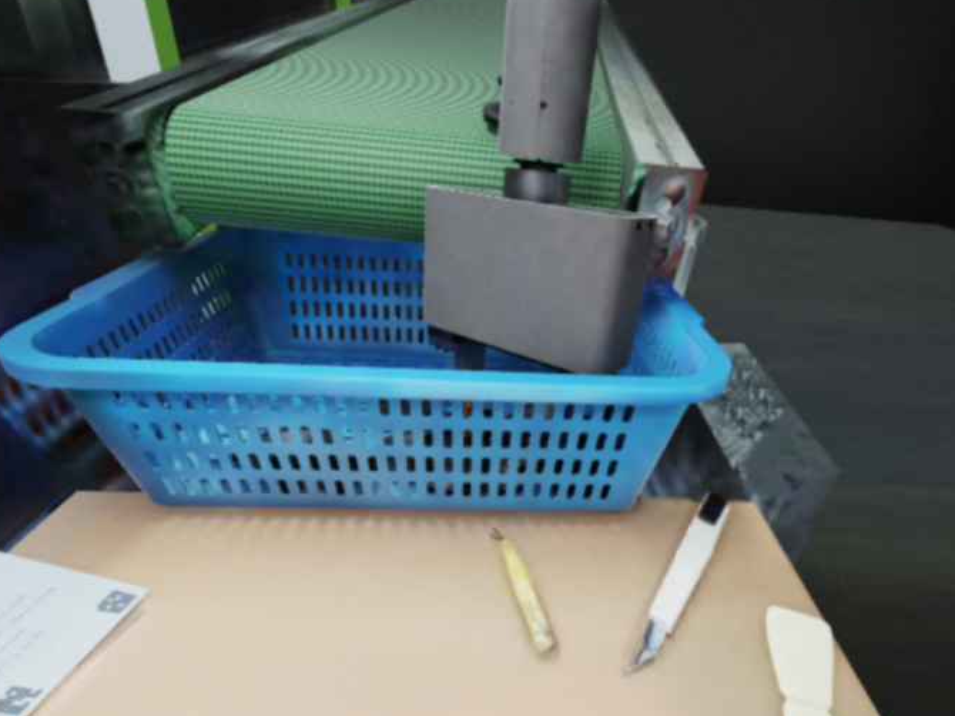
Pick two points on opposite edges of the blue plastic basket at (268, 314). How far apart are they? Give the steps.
True size ≈ 36.3 cm
Edges: (1, 365), (730, 372)
Size in the image = √((730 - 1)² + (372 - 365)²) = 729 px
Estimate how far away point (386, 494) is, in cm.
34.6
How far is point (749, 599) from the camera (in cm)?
31.9
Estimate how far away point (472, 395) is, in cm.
27.5
